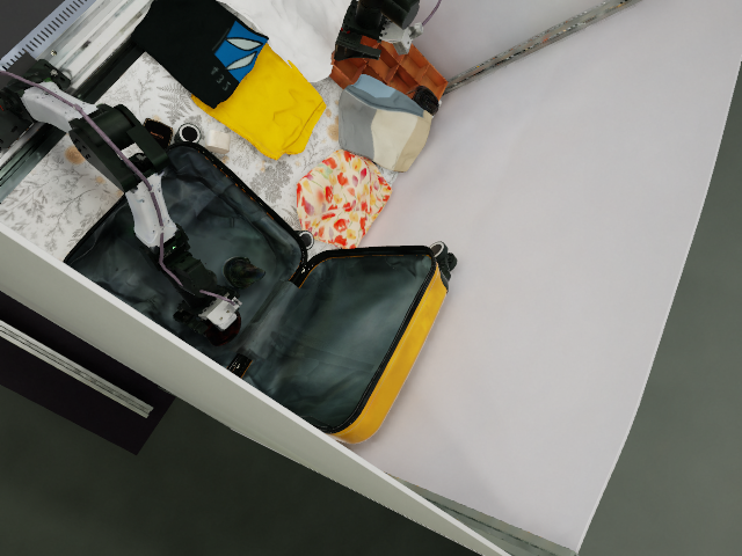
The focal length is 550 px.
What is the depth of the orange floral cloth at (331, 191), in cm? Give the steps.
Physical span: about 24.2 cm
Edges: (305, 174), (374, 220)
Span in the image = sqrt((374 - 305)^2 + (220 - 174)^2) = 83 px
Depth = focal length * physical span / span in the image = 550 * 24.2 / 83 = 160.4 cm
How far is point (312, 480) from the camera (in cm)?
228.8
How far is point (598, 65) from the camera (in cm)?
121.2
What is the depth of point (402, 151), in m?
1.63
